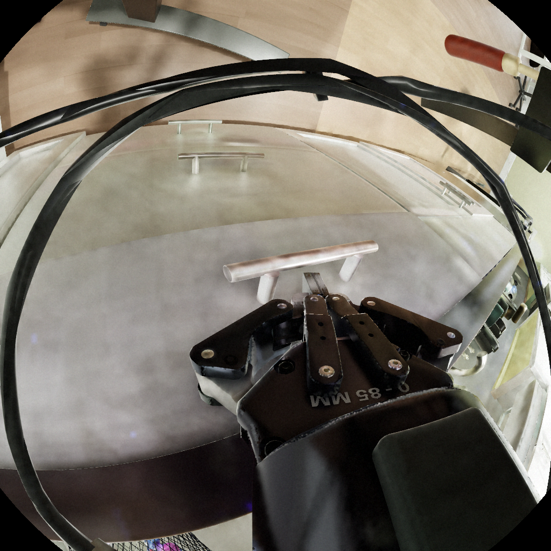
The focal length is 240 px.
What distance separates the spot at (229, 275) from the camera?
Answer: approximately 13.6 centimeters
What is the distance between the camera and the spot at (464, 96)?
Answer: approximately 4.4 centimeters
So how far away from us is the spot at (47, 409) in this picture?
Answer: approximately 7.6 centimeters
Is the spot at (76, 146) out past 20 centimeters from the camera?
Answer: yes
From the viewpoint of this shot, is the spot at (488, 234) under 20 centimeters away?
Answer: no
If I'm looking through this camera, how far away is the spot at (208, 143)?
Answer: approximately 43.6 centimeters
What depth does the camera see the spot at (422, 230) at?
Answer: approximately 32.2 centimeters
